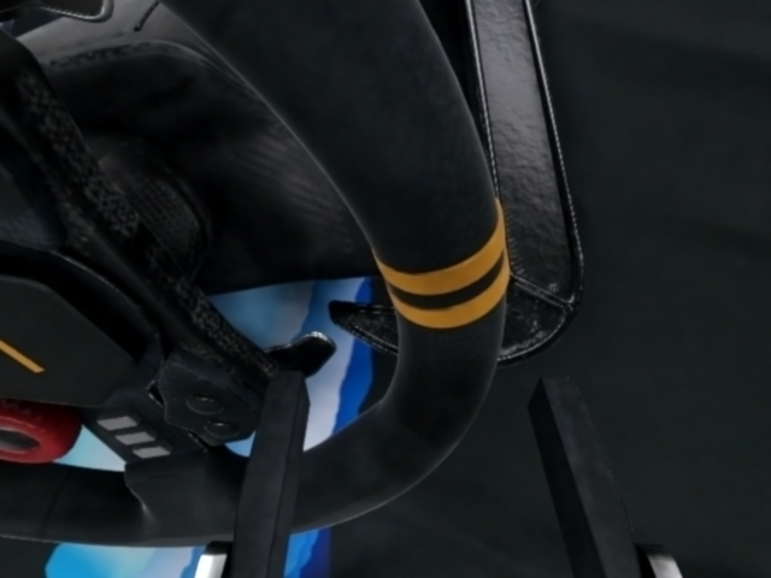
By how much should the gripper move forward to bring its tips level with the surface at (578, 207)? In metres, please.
0.145 metres
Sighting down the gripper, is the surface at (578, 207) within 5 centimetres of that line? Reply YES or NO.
NO
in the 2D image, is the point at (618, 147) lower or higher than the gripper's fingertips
Higher
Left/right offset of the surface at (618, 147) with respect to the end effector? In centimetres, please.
Right by 13.2 centimetres
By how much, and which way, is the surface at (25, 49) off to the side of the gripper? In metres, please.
Left by 0.085 metres
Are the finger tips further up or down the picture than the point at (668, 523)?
Up
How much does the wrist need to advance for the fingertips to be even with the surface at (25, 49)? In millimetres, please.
28 millimetres
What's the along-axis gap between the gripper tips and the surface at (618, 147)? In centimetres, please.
17.2 centimetres
